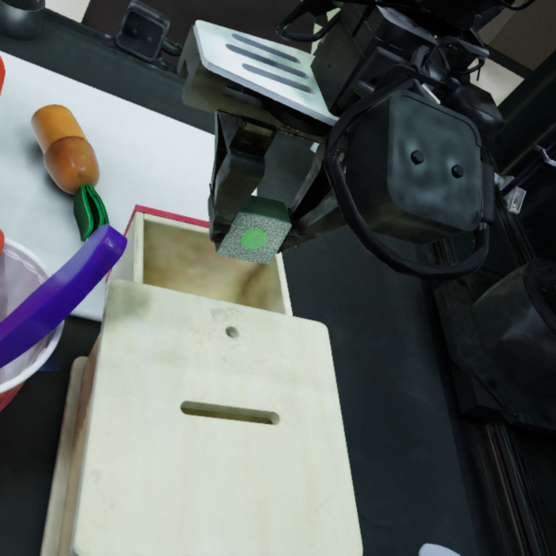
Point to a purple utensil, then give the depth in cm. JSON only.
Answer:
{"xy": [58, 296], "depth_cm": 26.0}

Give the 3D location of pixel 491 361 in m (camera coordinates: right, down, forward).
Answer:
(0.220, 0.086, 0.554)

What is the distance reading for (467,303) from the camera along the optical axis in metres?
0.60

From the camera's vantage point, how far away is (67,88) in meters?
0.54

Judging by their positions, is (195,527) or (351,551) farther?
(351,551)

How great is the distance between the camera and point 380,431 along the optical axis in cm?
48.6

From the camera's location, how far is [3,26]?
0.55 m

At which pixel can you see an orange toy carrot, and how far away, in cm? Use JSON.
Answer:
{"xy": [76, 169], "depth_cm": 43.9}

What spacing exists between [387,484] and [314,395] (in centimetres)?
17.4

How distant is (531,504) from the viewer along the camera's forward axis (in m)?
0.50

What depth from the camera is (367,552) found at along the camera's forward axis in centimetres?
41.1

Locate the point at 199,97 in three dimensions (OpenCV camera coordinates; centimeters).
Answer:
(-3.5, -8.1, 24.2)

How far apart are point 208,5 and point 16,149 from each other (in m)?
0.85

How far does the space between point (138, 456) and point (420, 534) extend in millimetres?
286

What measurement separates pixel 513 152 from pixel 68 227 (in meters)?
0.82

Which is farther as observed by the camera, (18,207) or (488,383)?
(488,383)

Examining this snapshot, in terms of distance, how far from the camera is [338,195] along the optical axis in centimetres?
18.6

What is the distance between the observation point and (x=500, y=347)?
0.55 m

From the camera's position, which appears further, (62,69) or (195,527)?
(62,69)
